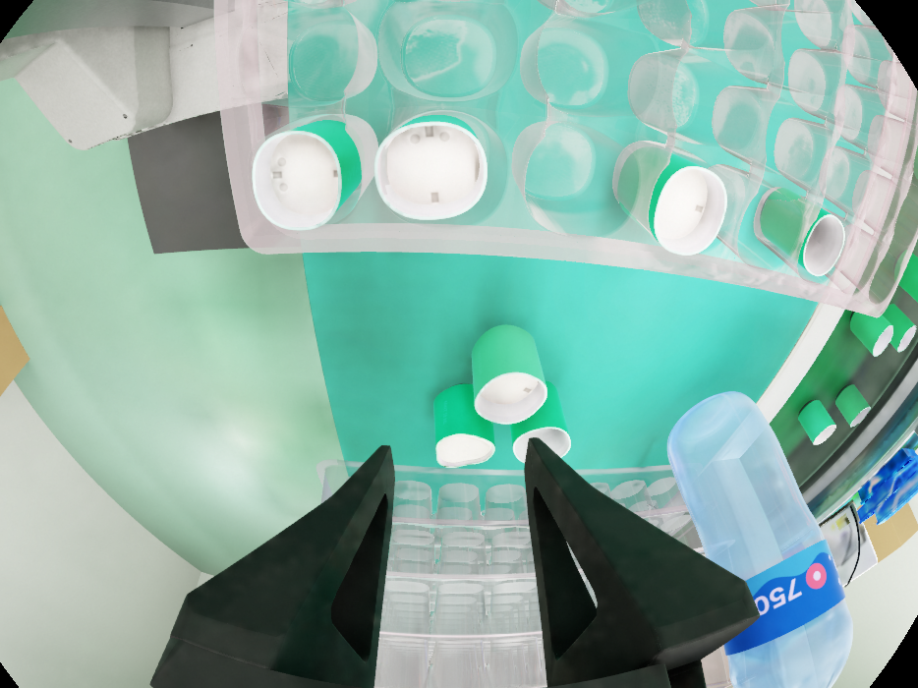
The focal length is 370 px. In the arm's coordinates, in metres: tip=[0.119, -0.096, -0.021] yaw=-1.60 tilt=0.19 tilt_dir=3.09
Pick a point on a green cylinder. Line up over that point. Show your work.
Green cylinder: at (517, 369)
Going straight down, the gripper lands at: (457, 318)
Gap right in the picture ≈ 0.023 m
Gap up in the picture ≈ -0.001 m
Picture right, in the arm's axes = (cos(yaw), sin(yaw)) = (cos(-1.60), sin(-1.60)) = (-0.029, -1.000)
Picture up, in the arm's axes = (-sin(yaw), cos(yaw)) = (1.000, -0.029)
Move = gap right × picture right + gap up × picture up = 0.023 × (-0.029, -1.000) + (-0.001) × (1.000, -0.029) = (-0.002, -0.023) m
Target = tip + move = (0.119, -0.096) + (-0.002, -0.023) = (0.117, -0.119) m
Length of the move = √((-0.002)² + (-0.023)²) = 0.023 m
Lined up before moving (within 0.02 m)? 0.023 ≥ 0.02, so no
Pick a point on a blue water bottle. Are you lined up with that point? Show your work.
Blue water bottle: at (743, 482)
Going straight down, the gripper lands at: (457, 318)
Gap right in the picture ≈ 0.155 m
Gap up in the picture ≈ -0.057 m
Picture right, in the arm's axes = (cos(yaw), sin(yaw)) = (cos(-1.60), sin(-1.60)) = (-0.029, -1.000)
Picture up, in the arm's axes = (-sin(yaw), cos(yaw)) = (1.000, -0.029)
Move = gap right × picture right + gap up × picture up = 0.155 × (-0.029, -1.000) + (-0.057) × (1.000, -0.029) = (-0.061, -0.153) m
Target = tip + move = (0.119, -0.096) + (-0.061, -0.153) = (0.058, -0.249) m
Length of the move = √((-0.061)² + (-0.153)²) = 0.165 m
Lined up (within 0.02 m)? 0.165 ≥ 0.02, so no
